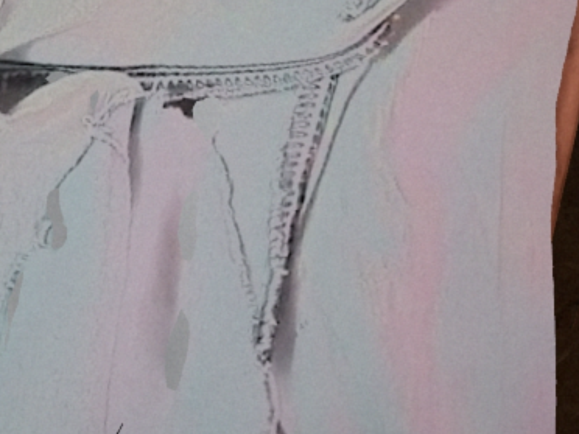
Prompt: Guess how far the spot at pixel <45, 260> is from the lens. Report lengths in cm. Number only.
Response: 19

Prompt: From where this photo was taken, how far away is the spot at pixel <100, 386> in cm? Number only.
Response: 18

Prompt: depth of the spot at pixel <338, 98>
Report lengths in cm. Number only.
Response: 18

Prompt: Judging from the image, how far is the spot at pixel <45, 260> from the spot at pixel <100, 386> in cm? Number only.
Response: 5

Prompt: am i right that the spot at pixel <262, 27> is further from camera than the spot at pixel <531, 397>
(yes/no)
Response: yes

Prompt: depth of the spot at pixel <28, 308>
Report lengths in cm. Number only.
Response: 18

